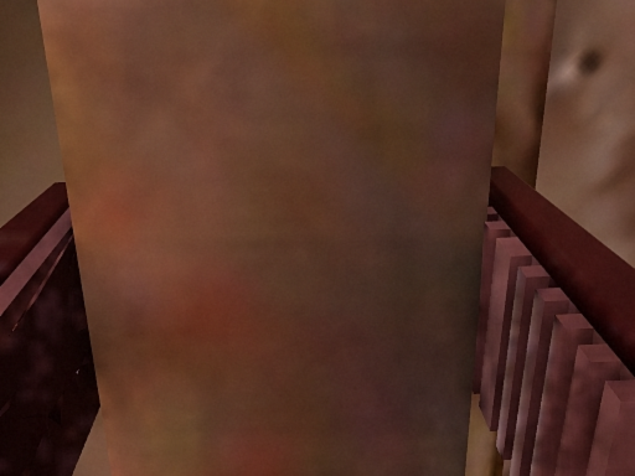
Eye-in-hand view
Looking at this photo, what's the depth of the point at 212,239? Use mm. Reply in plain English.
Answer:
The camera's distance to the point at 212,239 comes out to 61 mm.
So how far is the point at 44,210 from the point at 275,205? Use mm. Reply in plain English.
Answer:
The segment joining the point at 44,210 and the point at 275,205 has a length of 25 mm.
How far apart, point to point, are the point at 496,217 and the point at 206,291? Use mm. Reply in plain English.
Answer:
Taking depth into account, the point at 496,217 and the point at 206,291 are 31 mm apart.
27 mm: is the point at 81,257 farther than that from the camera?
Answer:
Yes.
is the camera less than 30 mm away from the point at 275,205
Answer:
No.
